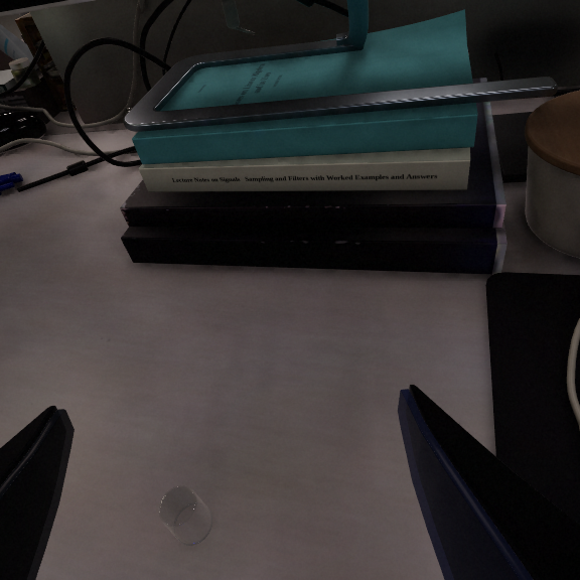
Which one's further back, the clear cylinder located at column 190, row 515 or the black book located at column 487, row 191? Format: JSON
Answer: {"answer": "black book"}
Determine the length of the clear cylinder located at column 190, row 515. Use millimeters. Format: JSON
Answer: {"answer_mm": 31}
